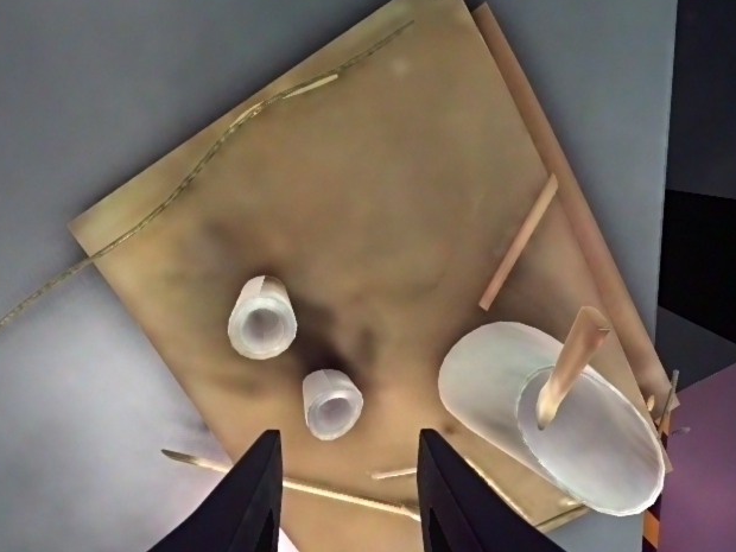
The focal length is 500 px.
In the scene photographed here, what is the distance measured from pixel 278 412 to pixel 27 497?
0.325 ft

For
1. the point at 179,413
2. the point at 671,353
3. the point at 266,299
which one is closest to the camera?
the point at 266,299

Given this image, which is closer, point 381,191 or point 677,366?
point 381,191

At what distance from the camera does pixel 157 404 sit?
16.8 cm

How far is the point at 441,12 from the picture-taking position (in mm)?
132

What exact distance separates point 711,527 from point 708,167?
0.987 metres

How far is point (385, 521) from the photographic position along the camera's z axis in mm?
173

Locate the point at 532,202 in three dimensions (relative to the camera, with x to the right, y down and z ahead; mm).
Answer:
(47, -22, 148)

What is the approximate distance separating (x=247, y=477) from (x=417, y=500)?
4.27 inches

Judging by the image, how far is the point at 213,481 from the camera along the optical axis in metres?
0.177

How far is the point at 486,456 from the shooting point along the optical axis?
0.170 metres

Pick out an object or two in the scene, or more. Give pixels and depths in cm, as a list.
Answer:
- long thin rod (323, 489): 16.5 cm
- thin stick (508, 259): 14.9 cm
- wooden stick (552, 395): 11.2 cm
- short white hollow cylinder (253, 317): 12.4 cm

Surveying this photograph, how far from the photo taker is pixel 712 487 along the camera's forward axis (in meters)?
1.257

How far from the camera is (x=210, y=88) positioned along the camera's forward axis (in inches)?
5.63

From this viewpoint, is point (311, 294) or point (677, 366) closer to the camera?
point (311, 294)

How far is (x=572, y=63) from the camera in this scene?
15.0 cm

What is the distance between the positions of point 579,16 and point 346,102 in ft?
0.241

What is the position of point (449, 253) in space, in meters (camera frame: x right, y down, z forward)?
(0.024, -0.007, 0.150)
